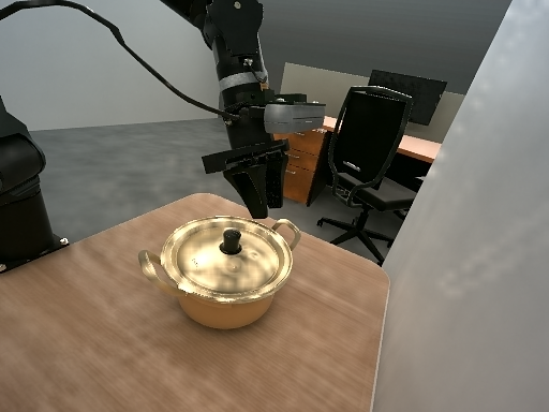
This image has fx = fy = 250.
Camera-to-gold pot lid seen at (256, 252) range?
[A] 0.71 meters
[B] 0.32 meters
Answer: B
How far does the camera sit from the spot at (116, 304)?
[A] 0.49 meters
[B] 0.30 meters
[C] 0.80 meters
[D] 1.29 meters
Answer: B
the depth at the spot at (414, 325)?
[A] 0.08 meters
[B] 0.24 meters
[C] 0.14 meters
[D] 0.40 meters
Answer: B
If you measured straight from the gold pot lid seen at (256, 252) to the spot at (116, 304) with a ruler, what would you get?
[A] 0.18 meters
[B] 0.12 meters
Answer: A
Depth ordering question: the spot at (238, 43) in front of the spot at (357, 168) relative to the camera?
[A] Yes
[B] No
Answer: A
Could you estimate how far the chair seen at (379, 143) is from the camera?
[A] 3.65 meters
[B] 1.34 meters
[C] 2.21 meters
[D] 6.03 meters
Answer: B
